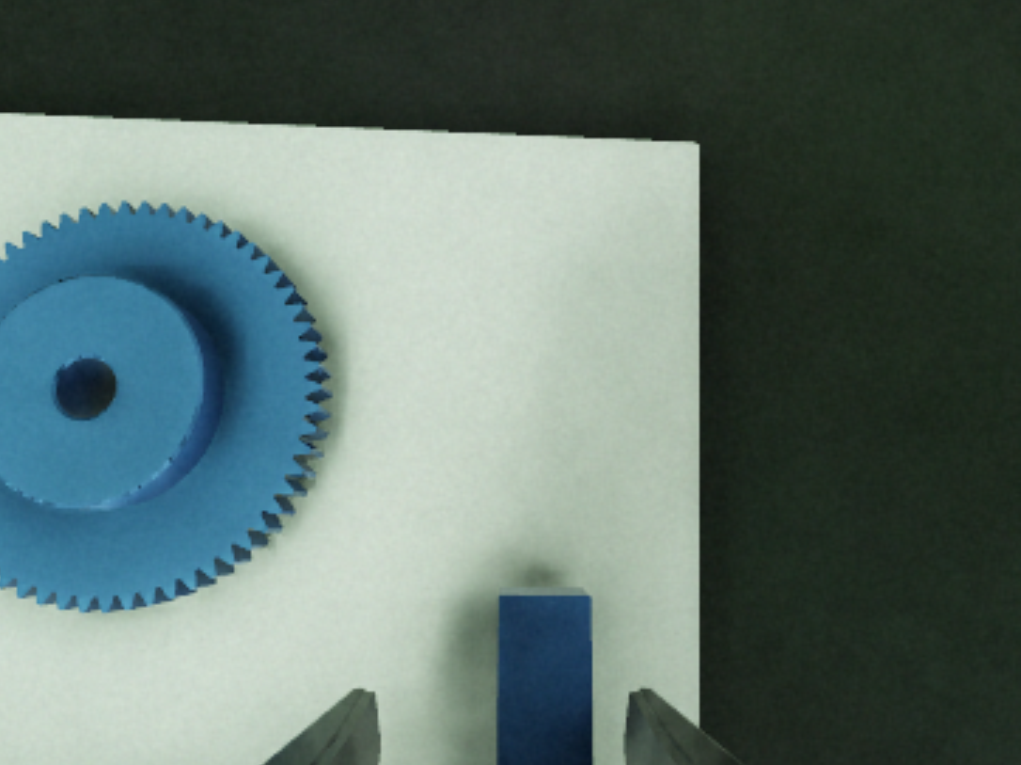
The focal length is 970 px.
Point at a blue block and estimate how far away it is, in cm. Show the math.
Pixel: (559, 687)
Edge pixels: (496, 681), (591, 681)
Size in the image = 591 − 496 = 95 px
True size ≈ 1.2 cm
Distance = focal length × true size ÷ size in the image = 970 × 1.2 ÷ 95 = 12.3 cm
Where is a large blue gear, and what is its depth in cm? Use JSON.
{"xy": [153, 396], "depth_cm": 13.6}
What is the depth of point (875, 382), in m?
0.16
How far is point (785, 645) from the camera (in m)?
0.15
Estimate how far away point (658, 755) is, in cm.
9.8
